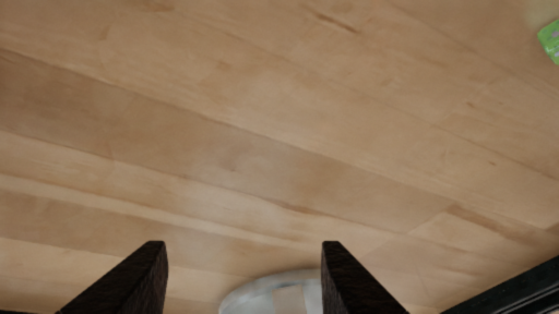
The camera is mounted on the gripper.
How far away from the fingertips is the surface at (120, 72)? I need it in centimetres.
12.9 cm
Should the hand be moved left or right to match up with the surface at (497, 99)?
right
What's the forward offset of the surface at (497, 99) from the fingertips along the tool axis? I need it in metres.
0.160 m
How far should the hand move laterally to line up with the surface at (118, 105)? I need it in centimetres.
left: 6.2 cm
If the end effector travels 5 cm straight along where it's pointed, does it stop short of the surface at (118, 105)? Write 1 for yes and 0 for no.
1
